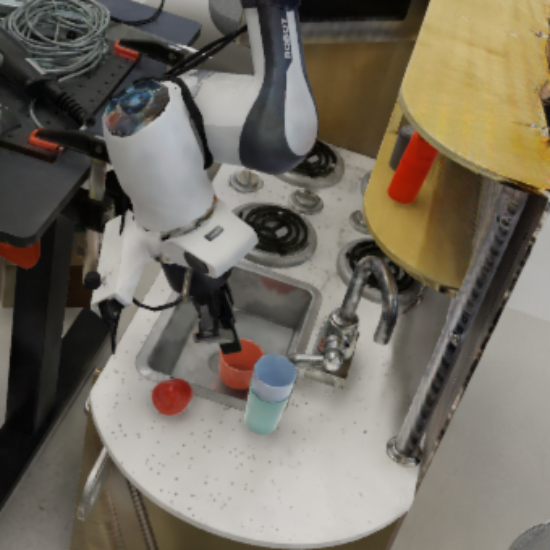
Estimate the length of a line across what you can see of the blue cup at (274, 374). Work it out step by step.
Physical size ≈ 5.5 cm
Edge pixels: (274, 354), (274, 402)
Apparent size = 402 - 354 = 48 px
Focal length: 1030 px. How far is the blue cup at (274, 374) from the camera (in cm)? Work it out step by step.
Depth = focal length × physical size / apparent size = 1030 × 5.5 / 48 = 118.0 cm
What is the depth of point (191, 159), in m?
1.013
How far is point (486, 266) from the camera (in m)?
1.023
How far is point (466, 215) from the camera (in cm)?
118.8
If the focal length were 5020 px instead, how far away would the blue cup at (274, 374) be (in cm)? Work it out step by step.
Depth = focal length × physical size / apparent size = 5020 × 5.5 / 48 = 575.2 cm
